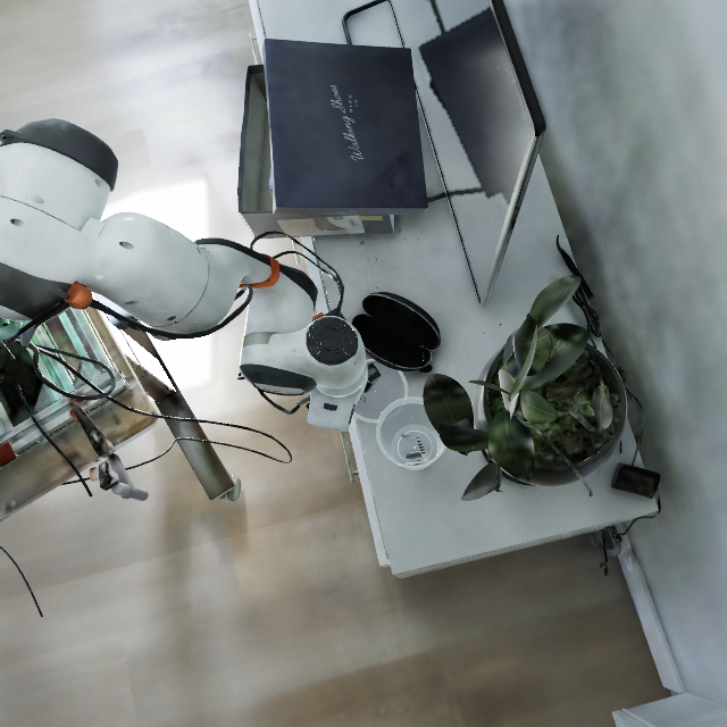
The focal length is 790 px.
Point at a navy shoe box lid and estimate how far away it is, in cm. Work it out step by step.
Location: (322, 90)
Edges: (339, 44), (350, 214)
Size in pixels = √((350 - 339)² + (214 - 44)²) = 170 px
Actual size ≈ 31.8 cm
Distance from the camera = focal length × actual size / size in pixels = 790 × 31.8 / 170 = 147.8 cm
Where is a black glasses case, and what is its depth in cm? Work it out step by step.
Location: (400, 326)
Edges: (360, 314), (433, 350)
Size in pixels = √((433 - 360)² + (350 - 314)²) = 81 px
Actual size ≈ 14.9 cm
Distance from the camera = focal length × actual size / size in pixels = 790 × 14.9 / 81 = 145.3 cm
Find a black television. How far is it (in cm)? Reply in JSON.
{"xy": [482, 90], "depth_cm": 103.9}
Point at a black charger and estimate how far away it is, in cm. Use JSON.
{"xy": [643, 483], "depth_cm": 130.4}
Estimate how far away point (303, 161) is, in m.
1.351
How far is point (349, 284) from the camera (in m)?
1.476
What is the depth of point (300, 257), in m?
1.885
